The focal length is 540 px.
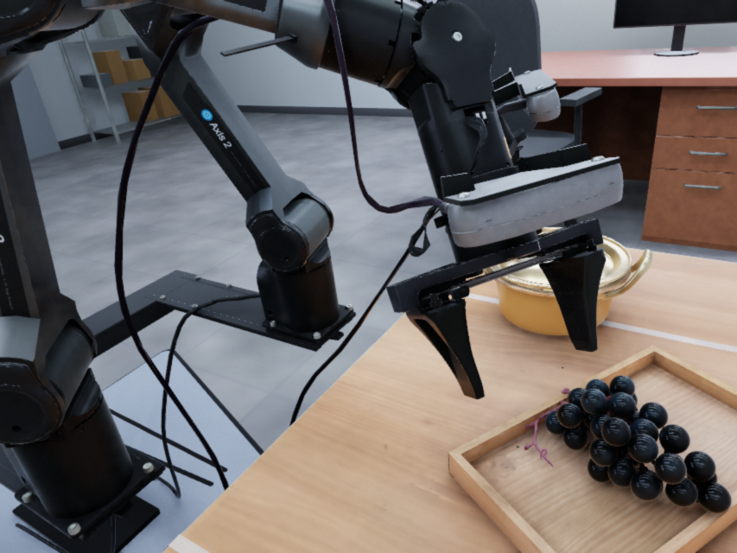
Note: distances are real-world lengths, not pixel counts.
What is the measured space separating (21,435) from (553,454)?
0.412 m

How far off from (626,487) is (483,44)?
1.144 feet

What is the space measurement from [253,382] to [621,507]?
155.0cm

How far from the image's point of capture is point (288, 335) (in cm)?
69.8

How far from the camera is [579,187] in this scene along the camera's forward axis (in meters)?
0.305

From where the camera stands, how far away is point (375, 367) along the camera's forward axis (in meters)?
0.607

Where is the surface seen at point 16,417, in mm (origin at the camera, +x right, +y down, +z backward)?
(-249, 100, -399)

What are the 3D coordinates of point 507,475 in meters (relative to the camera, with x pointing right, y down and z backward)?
(0.115, 0.164, -0.440)

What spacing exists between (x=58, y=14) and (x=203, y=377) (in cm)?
170.0

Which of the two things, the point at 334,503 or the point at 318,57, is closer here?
the point at 318,57

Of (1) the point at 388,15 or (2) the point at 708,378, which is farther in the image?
(2) the point at 708,378

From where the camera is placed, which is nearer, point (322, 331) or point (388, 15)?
point (388, 15)

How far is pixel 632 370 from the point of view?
529 millimetres

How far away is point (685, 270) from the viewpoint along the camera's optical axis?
0.721 m

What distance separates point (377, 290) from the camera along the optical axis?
2.295 meters

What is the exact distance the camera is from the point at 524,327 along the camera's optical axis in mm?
629

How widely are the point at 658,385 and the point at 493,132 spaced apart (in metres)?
0.325

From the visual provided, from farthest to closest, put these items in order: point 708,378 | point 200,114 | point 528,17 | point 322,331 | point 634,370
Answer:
1. point 528,17
2. point 322,331
3. point 200,114
4. point 634,370
5. point 708,378

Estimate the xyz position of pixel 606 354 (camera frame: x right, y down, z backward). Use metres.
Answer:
(0.261, 0.086, -0.580)

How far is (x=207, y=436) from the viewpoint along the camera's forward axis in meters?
1.186

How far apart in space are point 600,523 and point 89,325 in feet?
2.311

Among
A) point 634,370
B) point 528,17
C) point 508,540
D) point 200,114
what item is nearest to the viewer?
point 508,540

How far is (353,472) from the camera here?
0.477 m
